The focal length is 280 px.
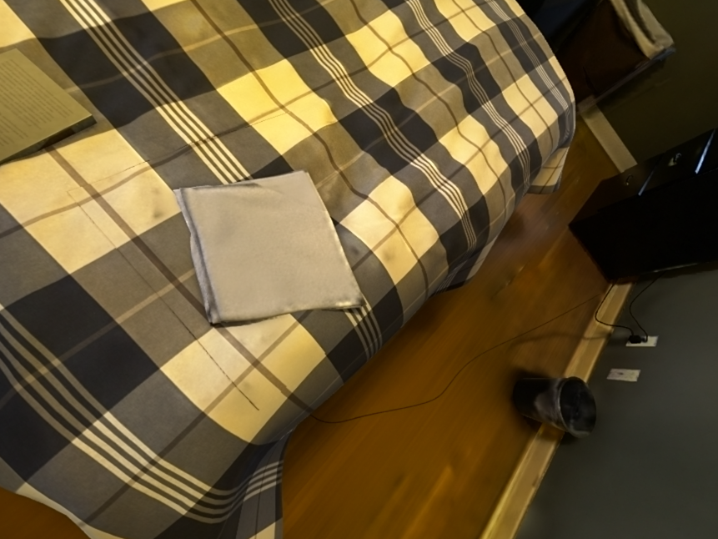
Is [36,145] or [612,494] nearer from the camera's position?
[36,145]

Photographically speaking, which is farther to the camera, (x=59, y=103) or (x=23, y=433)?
(x=59, y=103)

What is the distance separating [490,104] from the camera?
0.711 m

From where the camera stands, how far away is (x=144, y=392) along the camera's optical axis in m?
0.321

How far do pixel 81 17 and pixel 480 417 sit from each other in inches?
63.14

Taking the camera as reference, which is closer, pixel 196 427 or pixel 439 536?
pixel 196 427

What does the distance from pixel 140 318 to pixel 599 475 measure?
1528 millimetres

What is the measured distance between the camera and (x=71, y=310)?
1.084ft

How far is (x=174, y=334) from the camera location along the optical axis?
35.4 cm

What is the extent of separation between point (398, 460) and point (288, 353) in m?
0.944

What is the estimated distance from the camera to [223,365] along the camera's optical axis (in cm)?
34.8

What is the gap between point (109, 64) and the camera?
438mm

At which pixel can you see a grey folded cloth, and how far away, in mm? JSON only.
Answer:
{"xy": [288, 250], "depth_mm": 411}

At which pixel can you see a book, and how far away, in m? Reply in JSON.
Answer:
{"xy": [15, 94], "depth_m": 0.361}

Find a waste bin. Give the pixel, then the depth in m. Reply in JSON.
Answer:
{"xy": [554, 400], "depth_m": 1.102}

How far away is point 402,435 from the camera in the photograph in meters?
1.074

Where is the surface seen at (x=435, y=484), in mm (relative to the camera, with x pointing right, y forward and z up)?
(306, 1071, -845)

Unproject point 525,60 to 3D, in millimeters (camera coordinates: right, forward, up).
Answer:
(482, 806, 594)

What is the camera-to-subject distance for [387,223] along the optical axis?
483mm

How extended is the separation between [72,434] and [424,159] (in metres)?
0.641
